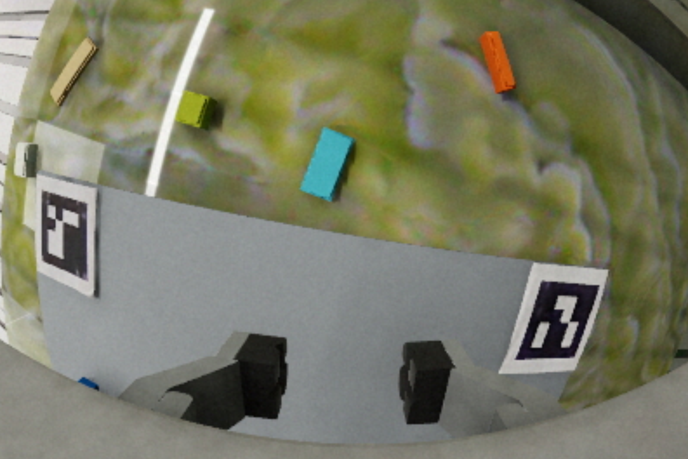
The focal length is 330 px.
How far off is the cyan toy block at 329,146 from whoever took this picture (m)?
~0.149 meters
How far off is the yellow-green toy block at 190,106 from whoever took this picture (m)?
~0.143 meters
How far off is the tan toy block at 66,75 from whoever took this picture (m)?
~0.150 meters
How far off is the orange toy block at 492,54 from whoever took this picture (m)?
~0.142 meters
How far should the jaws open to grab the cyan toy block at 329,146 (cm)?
~1.6 centimeters
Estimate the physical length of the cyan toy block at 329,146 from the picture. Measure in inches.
~1.2 inches
